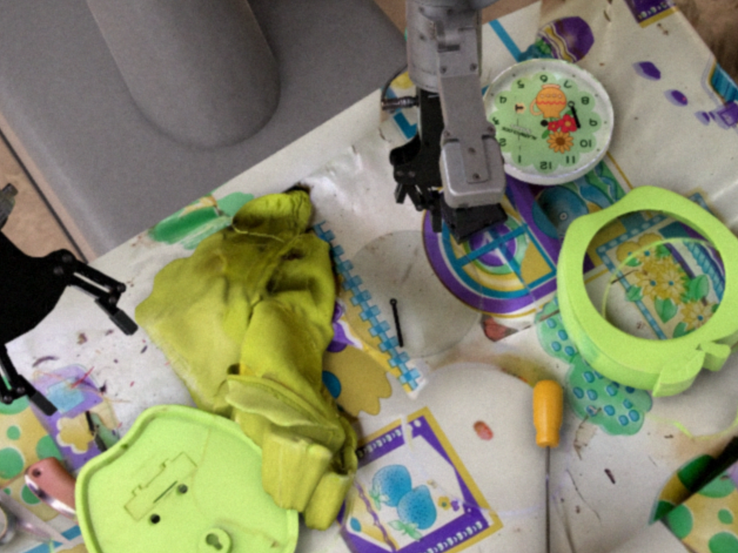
| the clear round disc at (415, 281) distance from lens | 1173 mm |
| depth to the orange handled screwdriver at (551, 405) | 1100 mm |
| distance from the spot at pixel (415, 371) to the green rag at (273, 292) | 137 mm |
| distance camera to the spot at pixel (362, 233) | 1195 mm |
| the orange handled screwdriver at (551, 405) ↔ the clear round disc at (415, 281) distance | 165 mm |
| the green rag at (273, 292) depth value | 1146 mm |
